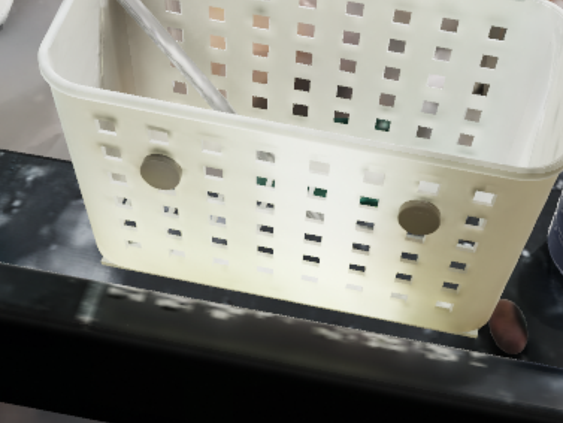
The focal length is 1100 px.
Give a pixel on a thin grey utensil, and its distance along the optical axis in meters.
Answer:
(203, 90), 0.404 meters

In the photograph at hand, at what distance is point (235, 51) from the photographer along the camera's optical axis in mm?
423

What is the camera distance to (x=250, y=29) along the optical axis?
414 millimetres

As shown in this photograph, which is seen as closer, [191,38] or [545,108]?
[545,108]

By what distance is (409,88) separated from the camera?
0.419 metres

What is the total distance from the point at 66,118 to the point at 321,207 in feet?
0.287

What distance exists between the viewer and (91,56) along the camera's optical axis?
0.393 metres

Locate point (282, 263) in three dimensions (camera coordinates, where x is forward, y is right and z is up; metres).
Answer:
(0.395, 0.001, -0.019)

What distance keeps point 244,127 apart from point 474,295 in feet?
0.358

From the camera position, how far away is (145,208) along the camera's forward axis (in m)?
0.385

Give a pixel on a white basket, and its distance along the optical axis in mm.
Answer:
(147, 151), 358 mm

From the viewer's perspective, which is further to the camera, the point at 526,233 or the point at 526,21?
the point at 526,21

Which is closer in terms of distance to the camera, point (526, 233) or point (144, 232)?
point (526, 233)

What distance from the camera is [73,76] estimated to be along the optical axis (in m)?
0.378

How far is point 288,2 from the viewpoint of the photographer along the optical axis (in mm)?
401

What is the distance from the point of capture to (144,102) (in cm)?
33.6

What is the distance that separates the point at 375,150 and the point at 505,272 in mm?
79

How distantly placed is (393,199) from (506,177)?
0.130ft

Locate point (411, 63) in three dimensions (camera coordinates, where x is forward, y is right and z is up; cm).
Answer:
(41.0, 4.9, 5.5)
